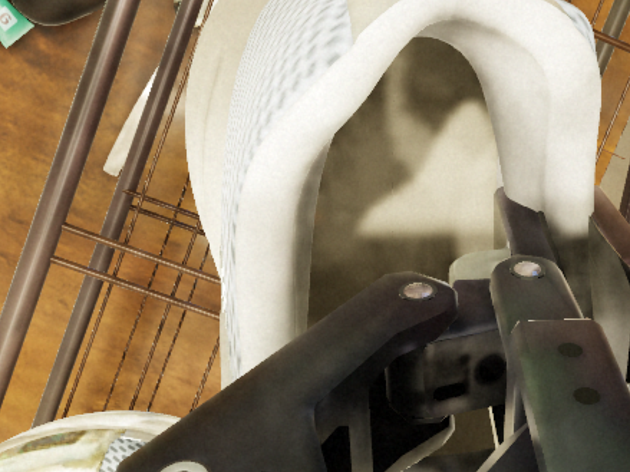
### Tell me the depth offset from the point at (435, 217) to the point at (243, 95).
-5.0 cm

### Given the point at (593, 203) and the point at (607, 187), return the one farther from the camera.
the point at (607, 187)

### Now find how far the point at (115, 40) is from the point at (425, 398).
29.9 cm

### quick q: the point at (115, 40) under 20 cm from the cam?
no

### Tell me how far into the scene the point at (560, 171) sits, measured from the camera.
13.8 cm

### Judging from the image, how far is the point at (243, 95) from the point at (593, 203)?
7.1 cm

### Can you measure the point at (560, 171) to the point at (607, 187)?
146.3 cm

